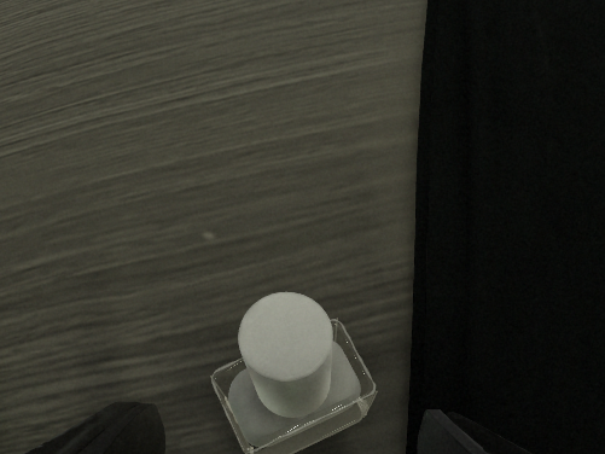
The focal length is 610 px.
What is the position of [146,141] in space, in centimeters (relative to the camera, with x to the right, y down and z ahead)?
(-5.2, -2.9, 19.9)

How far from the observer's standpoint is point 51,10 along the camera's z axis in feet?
0.78

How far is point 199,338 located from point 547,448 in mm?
98

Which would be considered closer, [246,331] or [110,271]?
[246,331]

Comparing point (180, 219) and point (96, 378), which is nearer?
point (96, 378)

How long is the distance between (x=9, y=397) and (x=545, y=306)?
155 millimetres

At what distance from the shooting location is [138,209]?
0.609 feet

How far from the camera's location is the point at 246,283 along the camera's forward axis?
0.17 meters

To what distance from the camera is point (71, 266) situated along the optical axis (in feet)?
0.58

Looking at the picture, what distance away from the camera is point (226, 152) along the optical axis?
19.5cm

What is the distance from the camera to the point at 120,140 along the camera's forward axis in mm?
199

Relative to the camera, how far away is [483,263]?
166 millimetres

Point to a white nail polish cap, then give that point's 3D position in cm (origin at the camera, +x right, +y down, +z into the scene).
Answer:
(301,350), at (0.0, 2.0, 9.7)

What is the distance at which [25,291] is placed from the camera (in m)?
0.17

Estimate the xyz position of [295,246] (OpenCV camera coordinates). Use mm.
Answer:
(-2, 6, 178)

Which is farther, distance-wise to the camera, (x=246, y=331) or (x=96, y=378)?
(x=96, y=378)

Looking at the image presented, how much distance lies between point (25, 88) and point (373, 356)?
0.536 feet

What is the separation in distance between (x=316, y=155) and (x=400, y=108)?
0.114 ft
